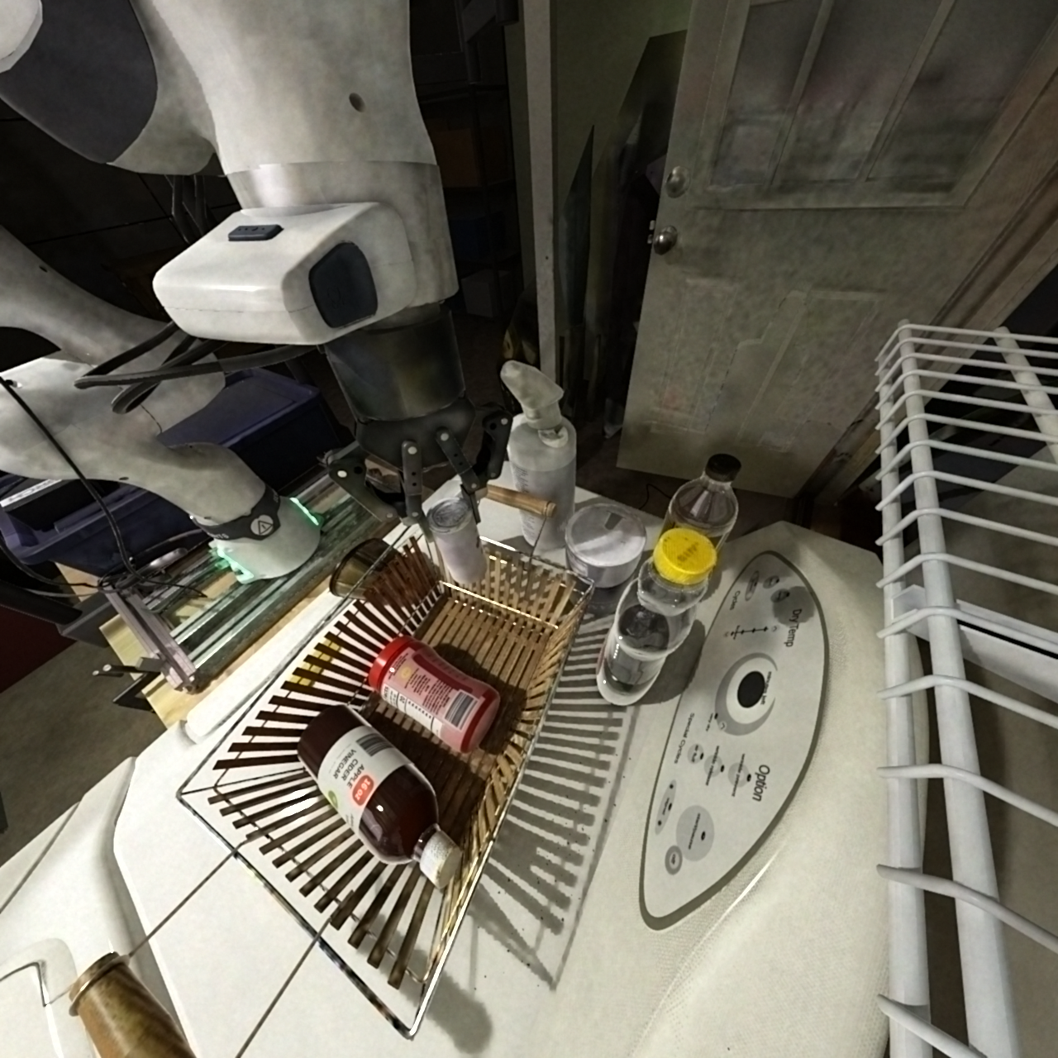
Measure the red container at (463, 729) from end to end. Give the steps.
Real size ≈ 12.9 cm
Endpoints: (388, 661), (489, 728)
Apparent size = √((489 - 388)² + (728 - 661)²) = 121 px
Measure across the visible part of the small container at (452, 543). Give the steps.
Real size ≈ 4.0 cm
Endpoints: (438, 546), (479, 534)
Apparent size = √((479 - 438)² + (546 - 534)²) = 43 px
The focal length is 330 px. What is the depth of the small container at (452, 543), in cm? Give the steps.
Depth = focal length × real size / apparent size = 330 × 4.0 / 43 = 30.7 cm
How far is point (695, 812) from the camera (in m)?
0.251
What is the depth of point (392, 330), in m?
0.167
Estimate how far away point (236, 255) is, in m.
0.114
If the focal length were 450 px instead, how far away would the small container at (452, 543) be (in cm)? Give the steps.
Depth = focal length × real size / apparent size = 450 × 4.0 / 43 = 41.9 cm
